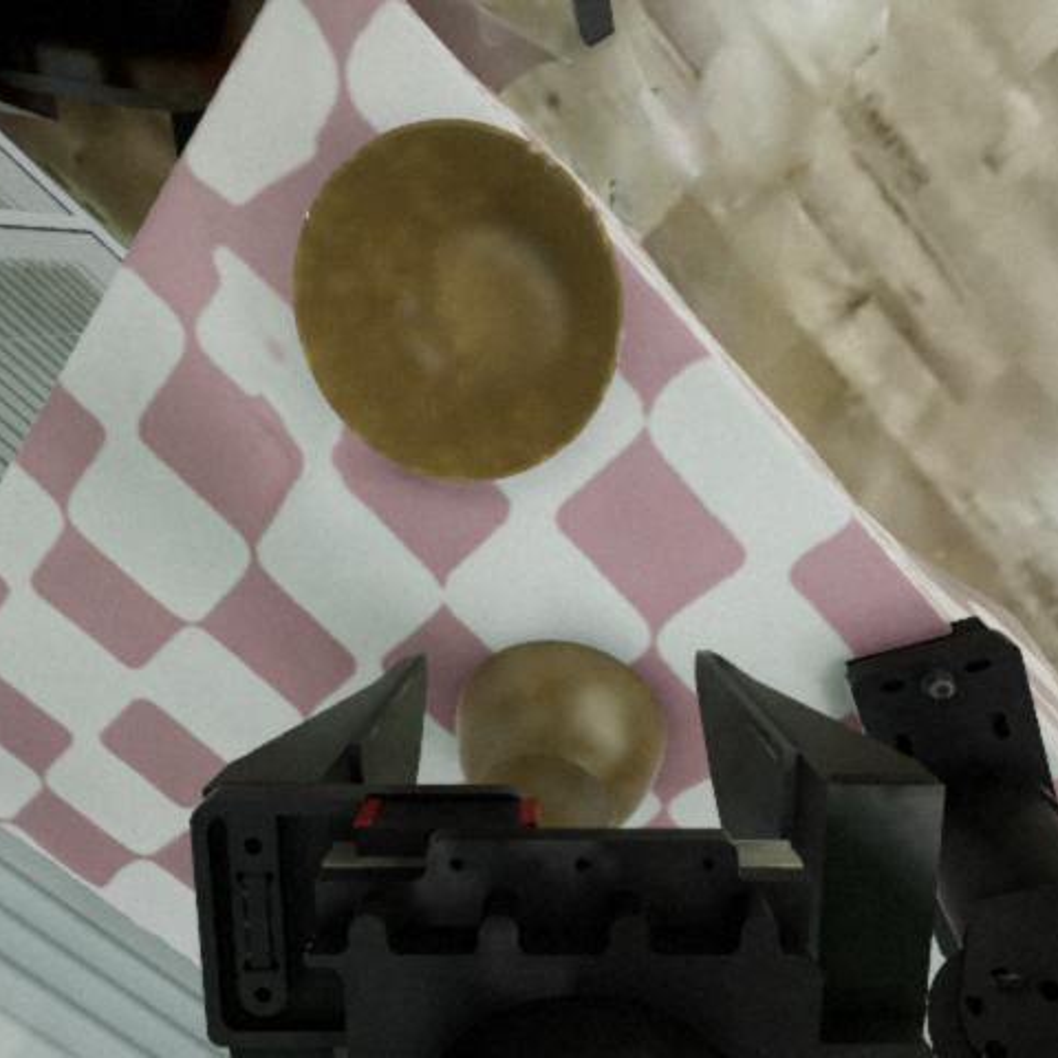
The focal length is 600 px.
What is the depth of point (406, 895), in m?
0.096
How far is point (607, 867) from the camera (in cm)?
9.6
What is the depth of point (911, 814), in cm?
11.3
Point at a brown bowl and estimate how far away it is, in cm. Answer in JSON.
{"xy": [477, 289], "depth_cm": 25.3}
